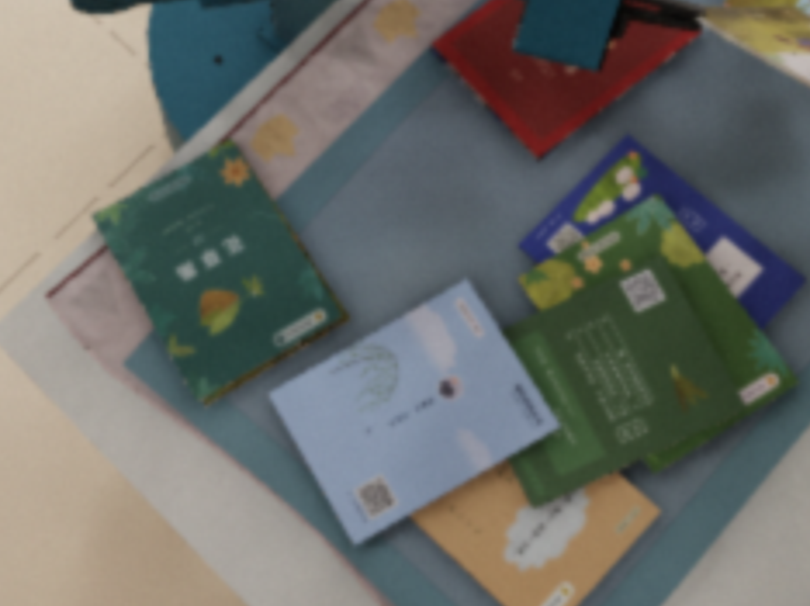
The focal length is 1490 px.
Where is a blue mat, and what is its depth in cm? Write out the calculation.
Pixel: (784, 154)
Edges: (319, 41), (788, 452)
Size in pixels = sqrt((788 - 319)**2 + (452 - 41)**2) = 624 px
Real size ~ 63.0 cm
Depth = focal length * real size / size in pixels = 1490 * 63.0 / 624 = 150.4 cm
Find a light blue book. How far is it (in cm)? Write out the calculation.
Pixel: (413, 431)
Edges: (311, 469), (513, 353)
Size in pixels = sqrt((513 - 311)**2 + (469 - 353)**2) = 233 px
Real size ~ 22.7 cm
Depth = focal length * real size / size in pixels = 1490 * 22.7 / 233 = 145.2 cm
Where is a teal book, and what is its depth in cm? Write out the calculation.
Pixel: (209, 316)
Edges: (164, 176), (270, 359)
Size in pixels = sqrt((270 - 164)**2 + (359 - 176)**2) = 211 px
Real size ~ 22.7 cm
Depth = focal length * real size / size in pixels = 1490 * 22.7 / 211 = 160.3 cm
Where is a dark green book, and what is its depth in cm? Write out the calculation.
Pixel: (614, 334)
Edges: (564, 301), (639, 460)
Size in pixels = sqrt((639 - 564)**2 + (460 - 301)**2) = 176 px
Real size ~ 16.7 cm
Depth = focal length * real size / size in pixels = 1490 * 16.7 / 176 = 141.4 cm
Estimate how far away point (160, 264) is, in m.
1.528
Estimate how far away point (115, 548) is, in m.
2.189
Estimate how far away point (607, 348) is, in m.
1.459
